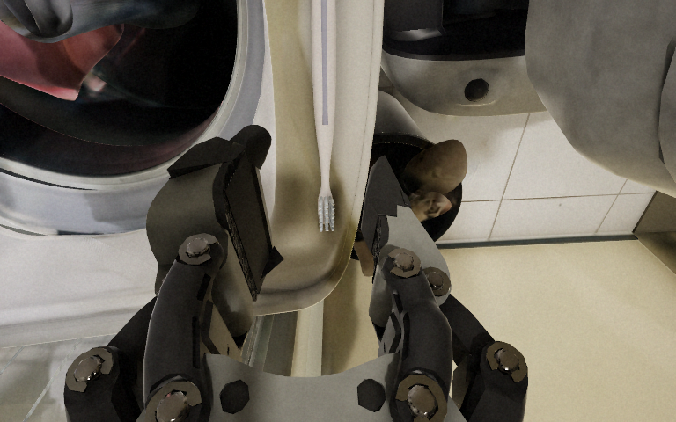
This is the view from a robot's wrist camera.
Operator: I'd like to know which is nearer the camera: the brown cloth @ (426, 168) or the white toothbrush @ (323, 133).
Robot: white toothbrush
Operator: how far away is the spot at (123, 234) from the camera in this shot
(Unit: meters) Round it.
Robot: 0.33
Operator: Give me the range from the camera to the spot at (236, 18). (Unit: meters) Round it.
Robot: 0.50
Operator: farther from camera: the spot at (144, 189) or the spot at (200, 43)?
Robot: spot at (200, 43)
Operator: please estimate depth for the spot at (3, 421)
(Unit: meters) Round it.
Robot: 0.47
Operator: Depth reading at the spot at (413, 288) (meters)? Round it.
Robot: 0.08
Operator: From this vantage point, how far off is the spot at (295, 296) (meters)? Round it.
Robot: 0.31
